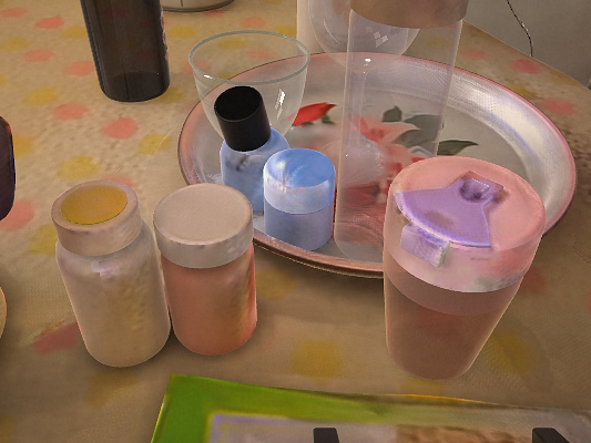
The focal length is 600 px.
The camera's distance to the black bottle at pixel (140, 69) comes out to 56.4 cm.
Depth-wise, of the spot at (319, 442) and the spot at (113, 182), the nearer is the spot at (319, 442).
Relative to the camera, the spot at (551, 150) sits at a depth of 48.9 cm.
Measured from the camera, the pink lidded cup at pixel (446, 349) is 31.8 cm away.
